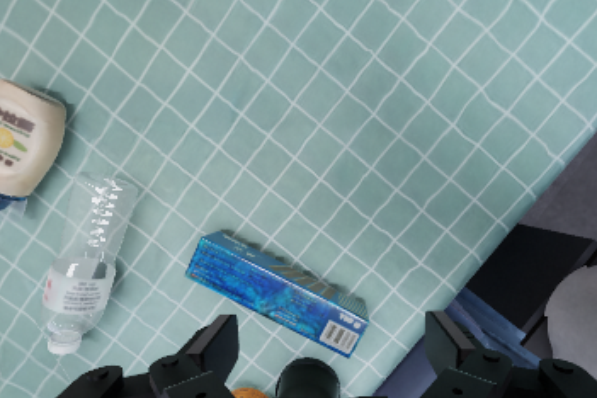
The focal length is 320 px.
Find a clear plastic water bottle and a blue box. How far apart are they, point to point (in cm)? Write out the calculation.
Clear plastic water bottle: pixel (70, 286), depth ≈ 34.3 cm
Blue box: pixel (349, 318), depth ≈ 35.2 cm
Difference across the image ≈ 30.2 cm
Depth difference = 35.2 − 34.3 = 0.9 cm
Total distance = √(difference across the image² + depth difference²) = √(30.2² + 0.9²) = 30.2 cm
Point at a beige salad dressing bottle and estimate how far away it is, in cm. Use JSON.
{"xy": [17, 113], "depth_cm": 33.1}
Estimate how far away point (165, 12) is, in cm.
35.3
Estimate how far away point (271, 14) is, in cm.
35.1
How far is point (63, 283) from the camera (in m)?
0.341
